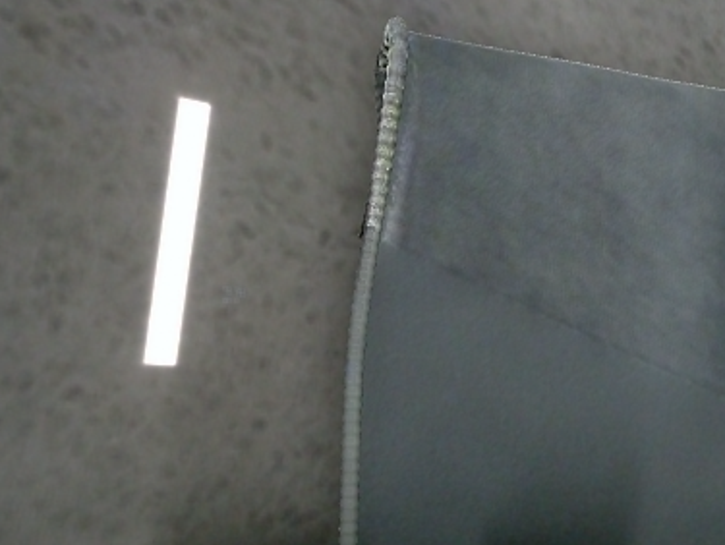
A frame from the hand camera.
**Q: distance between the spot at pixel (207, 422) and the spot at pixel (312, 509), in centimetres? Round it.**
Approximately 3 cm

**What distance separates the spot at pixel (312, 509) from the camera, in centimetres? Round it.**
Approximately 10 cm

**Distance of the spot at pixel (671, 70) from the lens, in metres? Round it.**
Approximately 0.12 m

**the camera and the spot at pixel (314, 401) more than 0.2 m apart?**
No

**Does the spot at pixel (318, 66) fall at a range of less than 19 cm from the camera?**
Yes

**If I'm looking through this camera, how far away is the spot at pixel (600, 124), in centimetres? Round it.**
Approximately 10 cm

